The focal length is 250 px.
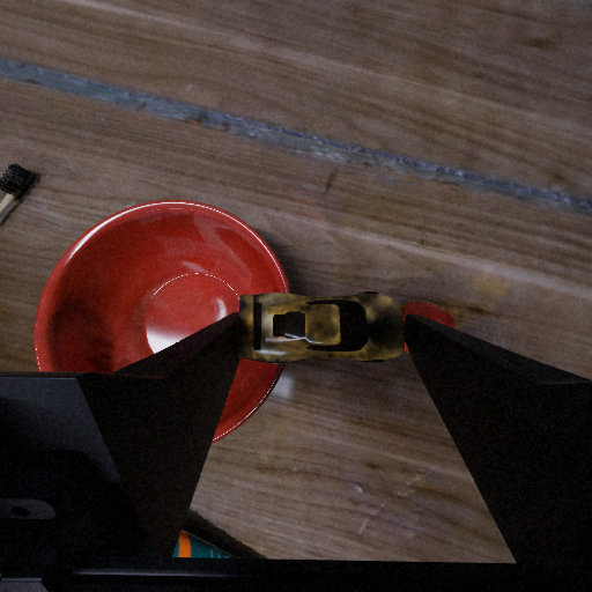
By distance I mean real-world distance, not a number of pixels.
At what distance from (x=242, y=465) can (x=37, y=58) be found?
435mm

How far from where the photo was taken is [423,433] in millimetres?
205

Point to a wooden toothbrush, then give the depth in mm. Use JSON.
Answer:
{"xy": [14, 190], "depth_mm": 222}

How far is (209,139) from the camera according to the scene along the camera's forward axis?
24.1 cm

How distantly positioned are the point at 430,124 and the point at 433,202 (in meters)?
0.083

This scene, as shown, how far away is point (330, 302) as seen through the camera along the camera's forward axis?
10.1cm

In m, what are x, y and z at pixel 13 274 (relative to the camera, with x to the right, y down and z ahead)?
(-0.247, -0.019, 0.219)

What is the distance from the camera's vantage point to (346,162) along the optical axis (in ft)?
0.787

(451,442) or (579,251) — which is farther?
(579,251)

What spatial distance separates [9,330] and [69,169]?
0.499 feet

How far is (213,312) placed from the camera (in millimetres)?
210

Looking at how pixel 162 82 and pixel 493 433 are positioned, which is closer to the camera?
pixel 493 433

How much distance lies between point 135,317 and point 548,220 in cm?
38.0

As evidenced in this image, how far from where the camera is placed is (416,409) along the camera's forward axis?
208mm

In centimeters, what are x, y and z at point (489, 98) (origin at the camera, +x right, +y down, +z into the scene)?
(19.6, -19.9, 25.3)

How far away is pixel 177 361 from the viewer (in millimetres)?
64

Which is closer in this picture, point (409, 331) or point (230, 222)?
point (409, 331)

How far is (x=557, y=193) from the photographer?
0.239 metres
